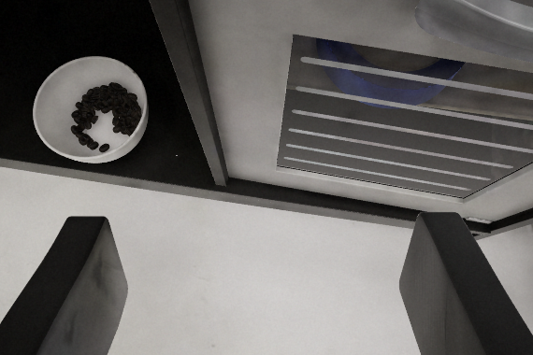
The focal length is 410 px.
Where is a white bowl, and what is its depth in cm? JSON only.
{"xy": [57, 135], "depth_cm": 43.8}
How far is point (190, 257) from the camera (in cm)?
50.9
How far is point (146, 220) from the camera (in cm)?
52.0
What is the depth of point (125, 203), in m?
0.525
